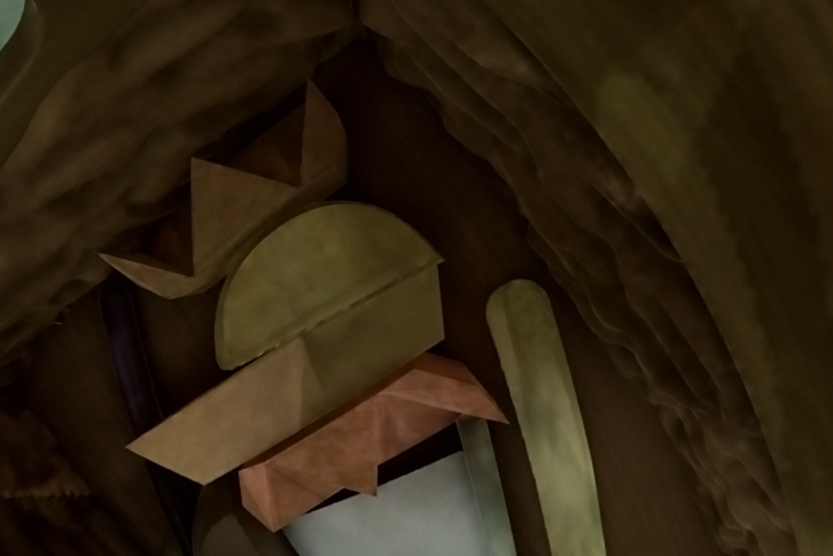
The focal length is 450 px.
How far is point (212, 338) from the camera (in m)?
0.13
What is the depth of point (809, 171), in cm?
2.6
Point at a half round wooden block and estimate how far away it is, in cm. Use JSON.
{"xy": [278, 286], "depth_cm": 10.1}
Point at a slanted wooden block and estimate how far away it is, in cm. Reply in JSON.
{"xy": [263, 391], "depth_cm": 10.5}
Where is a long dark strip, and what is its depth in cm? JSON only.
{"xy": [139, 381], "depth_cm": 12.0}
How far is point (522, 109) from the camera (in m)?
0.07
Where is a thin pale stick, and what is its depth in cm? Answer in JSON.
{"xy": [492, 485], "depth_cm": 11.6}
